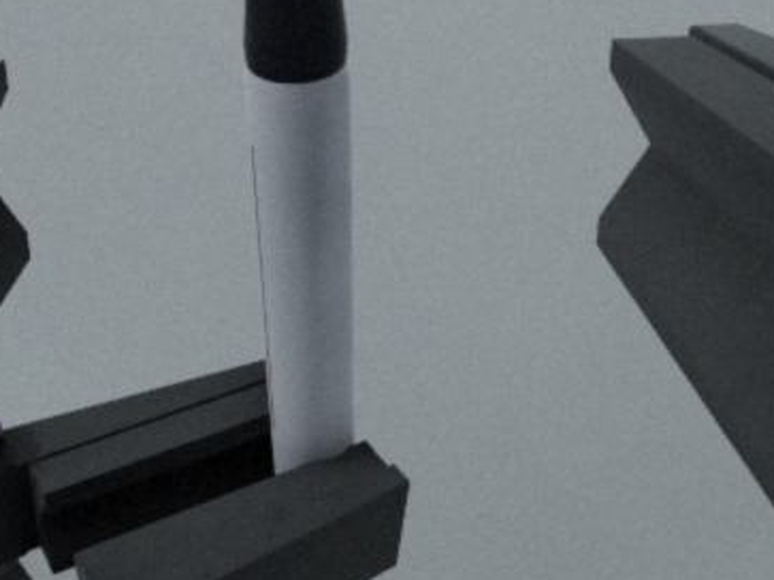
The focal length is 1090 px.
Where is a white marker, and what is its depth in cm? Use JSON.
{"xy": [297, 79], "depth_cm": 14.4}
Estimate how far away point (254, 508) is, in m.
0.181
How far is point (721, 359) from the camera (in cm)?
7.9
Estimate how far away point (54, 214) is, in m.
0.456
